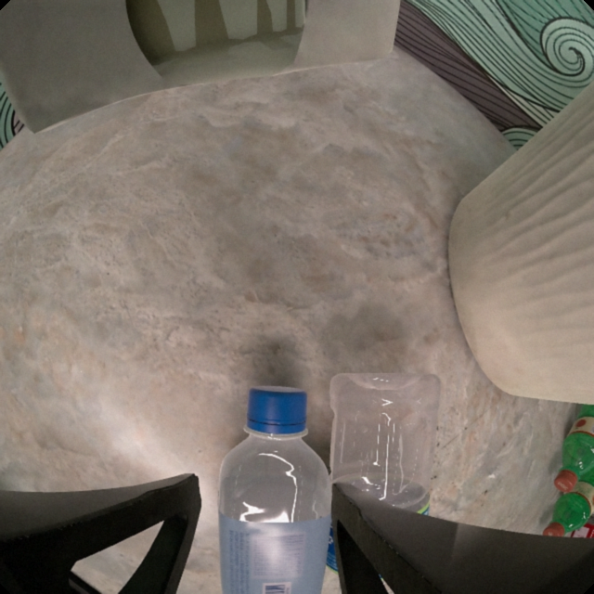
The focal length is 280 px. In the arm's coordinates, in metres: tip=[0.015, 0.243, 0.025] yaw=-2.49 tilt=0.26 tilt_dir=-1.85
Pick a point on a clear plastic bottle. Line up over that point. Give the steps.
Clear plastic bottle: pixel (252, 486)
Going straight down, the gripper lands at: (253, 448)
Error right in the picture ≈ 0.000 m
Error up in the picture ≈ -0.014 m
Picture right, in the arm's axes = (cos(yaw), sin(yaw)) = (cos(-2.49), sin(-2.49)) = (-0.795, -0.606)
Picture up, in the arm's axes = (-sin(yaw), cos(yaw)) = (0.606, -0.795)
Move = error right * picture right + error up * picture up = 0.000 * (-0.795, -0.606) + (-0.014) * (0.606, -0.795) = (-0.008, 0.011) m
Target = tip + move = (0.015, 0.243) + (-0.008, 0.011) = (0.007, 0.254) m
Length of the move = sqrt((-0.008)^2 + 0.011^2) = 0.014 m
Lined up to begin with (within 0.02 m)? 0.014 < 0.02, so yes
